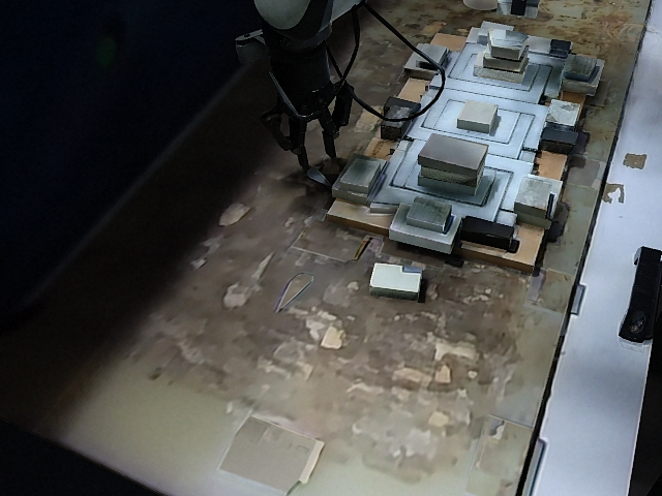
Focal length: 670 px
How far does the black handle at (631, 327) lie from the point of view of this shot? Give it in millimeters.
793
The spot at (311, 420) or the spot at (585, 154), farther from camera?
spot at (585, 154)
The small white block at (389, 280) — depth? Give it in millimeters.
844
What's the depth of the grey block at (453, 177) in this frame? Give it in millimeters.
907
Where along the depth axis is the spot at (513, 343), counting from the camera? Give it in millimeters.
789
